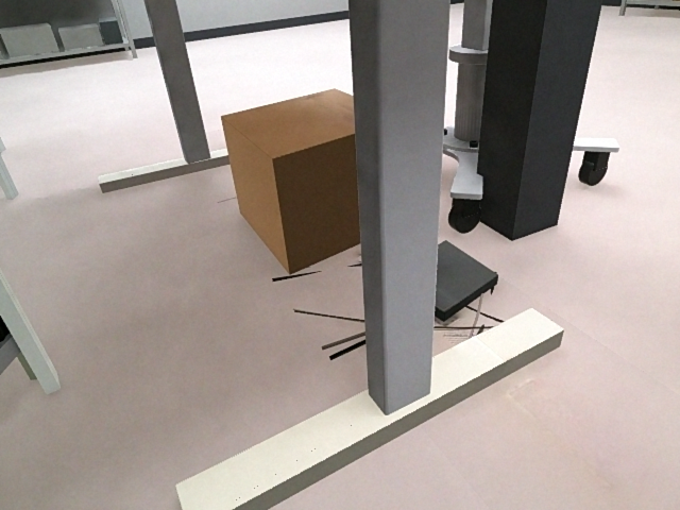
camera-to-point at (283,174) distance:
0.930 m.
camera-to-point at (197,136) distance:
1.545 m.
camera-to-point at (428,84) distance:
0.452 m.
camera-to-point at (549,119) distance:
0.972 m.
camera-to-point at (15,310) distance:
0.715 m.
